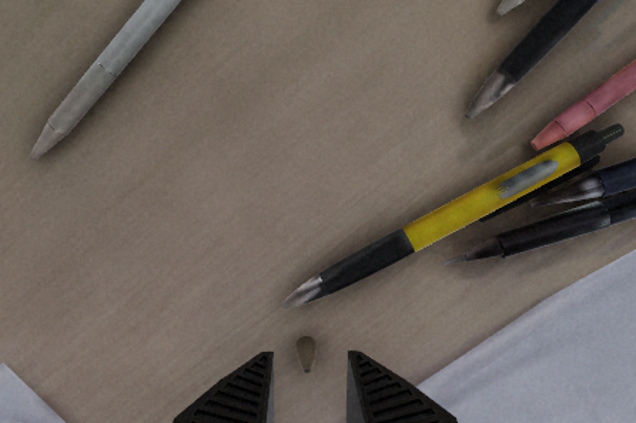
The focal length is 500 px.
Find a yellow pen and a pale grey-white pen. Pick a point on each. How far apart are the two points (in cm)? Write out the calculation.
Yellow pen: pixel (428, 231), depth: about 19.4 cm
Pale grey-white pen: pixel (149, 13), depth: about 17.8 cm
Difference across the image: about 13.0 cm
Depth difference = 19.4 - 17.8 = 1.6 cm
Distance = sqrt(difference across the image^2 + depth difference^2) = sqrt(13.0^2 + 1.6^2) = 13.1 cm
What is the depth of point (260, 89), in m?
0.193
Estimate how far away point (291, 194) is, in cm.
20.3
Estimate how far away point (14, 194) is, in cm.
20.3
